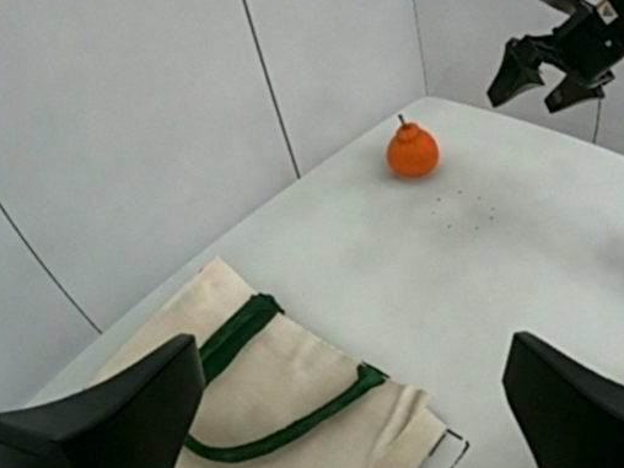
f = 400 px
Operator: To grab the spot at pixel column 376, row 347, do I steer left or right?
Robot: right
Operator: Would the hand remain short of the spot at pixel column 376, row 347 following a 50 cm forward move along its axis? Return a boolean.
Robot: false
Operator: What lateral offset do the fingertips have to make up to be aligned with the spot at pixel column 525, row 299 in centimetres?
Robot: right 19.8 cm
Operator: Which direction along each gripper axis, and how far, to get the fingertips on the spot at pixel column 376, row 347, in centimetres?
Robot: right 2.8 cm, then down 16.3 cm, then forward 24.5 cm
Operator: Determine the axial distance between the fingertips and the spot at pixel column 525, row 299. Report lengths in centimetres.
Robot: ~26.6 cm
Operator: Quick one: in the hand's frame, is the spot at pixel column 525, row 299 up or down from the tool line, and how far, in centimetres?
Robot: down 12.4 cm
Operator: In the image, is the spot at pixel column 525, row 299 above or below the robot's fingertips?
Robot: above
